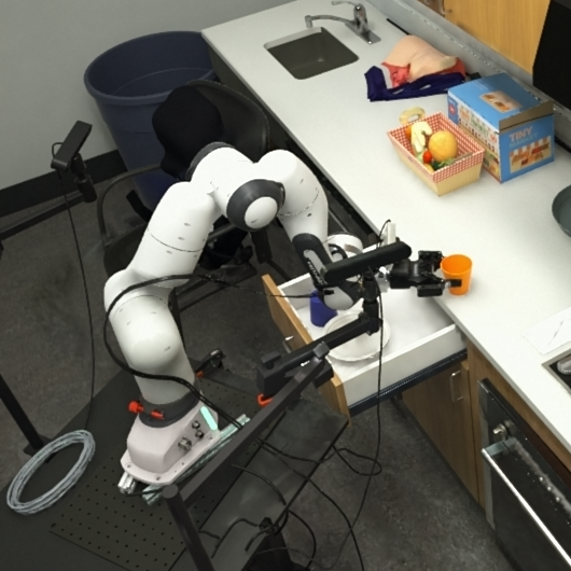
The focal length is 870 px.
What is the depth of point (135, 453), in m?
1.811
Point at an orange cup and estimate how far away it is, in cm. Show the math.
Position in the image: (461, 268)
Opposite edges: (456, 254), (456, 296)
Size in the image = 296 − 254 = 42 px
Actual size ≈ 10.0 cm
Depth = focal length × actual size ÷ size in the image = 870 × 10.0 ÷ 42 = 207.1 cm
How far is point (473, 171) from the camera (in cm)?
239.1
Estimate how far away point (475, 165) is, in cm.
237.8
